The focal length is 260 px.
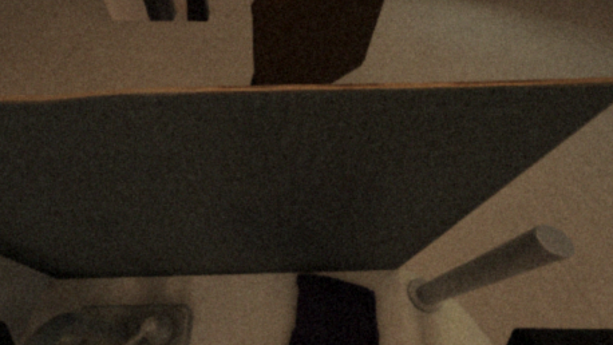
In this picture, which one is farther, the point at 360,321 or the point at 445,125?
the point at 360,321

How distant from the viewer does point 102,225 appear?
0.719 feet

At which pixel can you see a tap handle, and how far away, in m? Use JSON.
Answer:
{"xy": [162, 324], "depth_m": 0.284}

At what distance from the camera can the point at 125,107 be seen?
120 mm

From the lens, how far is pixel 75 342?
0.270m

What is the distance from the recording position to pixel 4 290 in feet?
0.847

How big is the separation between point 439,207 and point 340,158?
4.99 inches

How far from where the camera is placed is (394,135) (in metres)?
0.165

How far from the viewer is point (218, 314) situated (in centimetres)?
33.5

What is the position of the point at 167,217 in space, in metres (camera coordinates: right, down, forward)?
(-0.124, 0.039, 0.219)

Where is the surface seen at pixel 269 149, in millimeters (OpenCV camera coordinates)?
(-25, -15, 161)

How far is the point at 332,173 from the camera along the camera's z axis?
19.1 centimetres

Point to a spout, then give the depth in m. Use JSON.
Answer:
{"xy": [40, 340], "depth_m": 0.172}

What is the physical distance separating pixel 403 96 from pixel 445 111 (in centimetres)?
2.9

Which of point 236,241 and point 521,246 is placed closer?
point 521,246

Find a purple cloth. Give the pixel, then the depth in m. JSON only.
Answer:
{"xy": [341, 341], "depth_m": 0.337}

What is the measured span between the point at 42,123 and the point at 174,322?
0.282 meters

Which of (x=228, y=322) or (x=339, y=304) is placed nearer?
(x=228, y=322)

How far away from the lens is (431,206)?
0.251 meters

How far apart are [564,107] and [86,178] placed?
293mm
